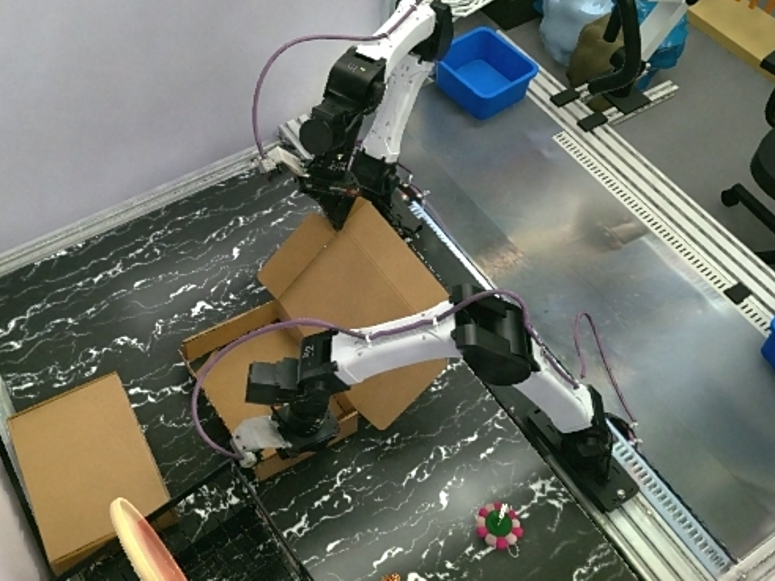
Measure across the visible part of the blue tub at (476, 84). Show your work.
Real size ~ 18.0 cm
Edge pixels: (460, 105), (509, 42)
Size in the image = sqrt((509 - 460)**2 + (105 - 42)**2) = 80 px
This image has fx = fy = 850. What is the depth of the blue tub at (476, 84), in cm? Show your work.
Depth = focal length * real size / size in the image = 850 * 18.0 / 80 = 191.2 cm
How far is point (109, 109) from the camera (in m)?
1.608
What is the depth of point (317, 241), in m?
1.457
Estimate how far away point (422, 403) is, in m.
1.449
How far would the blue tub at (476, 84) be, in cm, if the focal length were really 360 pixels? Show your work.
Depth = focal length * real size / size in the image = 360 * 18.0 / 80 = 81.0 cm
